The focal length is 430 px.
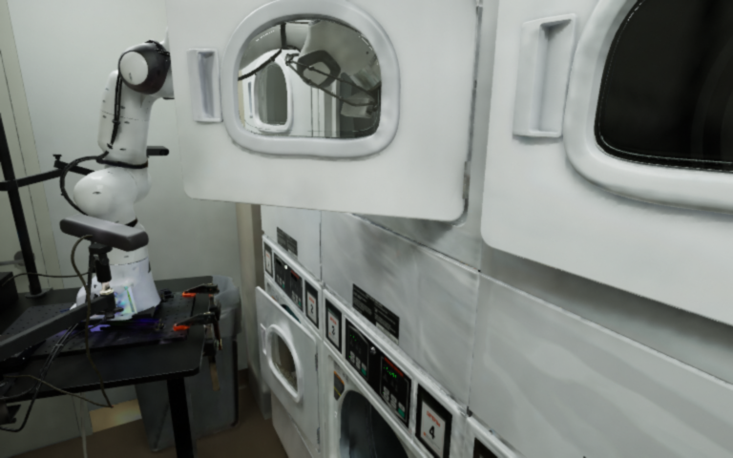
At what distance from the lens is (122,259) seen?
3.728 feet

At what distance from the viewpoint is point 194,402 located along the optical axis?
2192mm

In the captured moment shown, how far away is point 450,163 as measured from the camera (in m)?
0.740

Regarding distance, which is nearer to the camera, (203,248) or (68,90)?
(68,90)

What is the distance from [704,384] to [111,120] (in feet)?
3.944

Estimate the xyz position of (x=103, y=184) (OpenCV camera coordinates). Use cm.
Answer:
(-61.9, -10.4, 102.3)

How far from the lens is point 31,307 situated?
1.274m

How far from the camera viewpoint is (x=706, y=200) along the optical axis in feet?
1.305

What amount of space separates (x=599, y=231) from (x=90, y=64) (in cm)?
221.2

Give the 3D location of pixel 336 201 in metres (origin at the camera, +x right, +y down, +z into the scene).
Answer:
(-0.057, -0.052, 0.825)

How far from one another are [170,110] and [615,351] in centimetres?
217.3

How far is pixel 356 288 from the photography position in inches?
45.75

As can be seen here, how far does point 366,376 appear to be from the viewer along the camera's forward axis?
3.835 feet

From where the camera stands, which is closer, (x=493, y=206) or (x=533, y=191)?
(x=533, y=191)

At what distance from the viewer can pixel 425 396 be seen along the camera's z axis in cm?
92.6

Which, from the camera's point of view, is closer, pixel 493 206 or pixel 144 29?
pixel 493 206

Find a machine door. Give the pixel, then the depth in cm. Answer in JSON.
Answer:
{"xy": [301, 398], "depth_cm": 165.9}

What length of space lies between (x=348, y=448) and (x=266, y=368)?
636 mm
